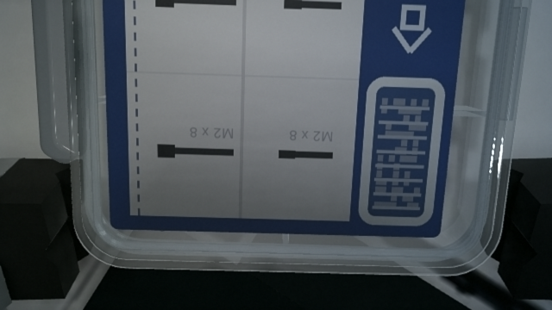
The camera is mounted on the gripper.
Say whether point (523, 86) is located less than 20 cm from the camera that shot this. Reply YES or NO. YES.
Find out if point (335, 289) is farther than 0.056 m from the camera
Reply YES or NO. YES.
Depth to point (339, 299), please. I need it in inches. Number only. 4.2
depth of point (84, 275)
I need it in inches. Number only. 4.2
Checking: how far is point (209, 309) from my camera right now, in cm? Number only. 10.6
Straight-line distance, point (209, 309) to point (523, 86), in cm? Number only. 8.0
